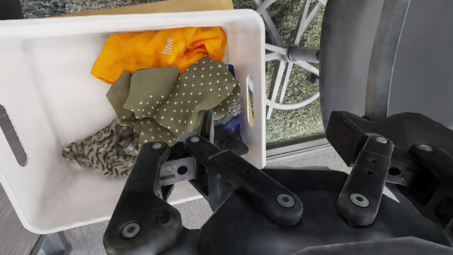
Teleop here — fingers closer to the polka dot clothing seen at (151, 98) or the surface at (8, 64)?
polka dot clothing seen at (151, 98)

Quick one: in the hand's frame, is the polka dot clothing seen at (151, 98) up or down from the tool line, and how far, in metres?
0.071 down

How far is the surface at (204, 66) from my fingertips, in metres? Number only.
0.249

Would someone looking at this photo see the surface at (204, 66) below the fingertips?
no

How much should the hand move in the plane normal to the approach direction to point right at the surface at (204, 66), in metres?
0.069 left; 0.023 down

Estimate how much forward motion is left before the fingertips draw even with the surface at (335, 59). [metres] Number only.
0.352

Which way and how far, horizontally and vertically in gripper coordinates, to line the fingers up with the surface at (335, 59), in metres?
0.212 right; 0.037 down

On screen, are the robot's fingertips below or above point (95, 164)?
above

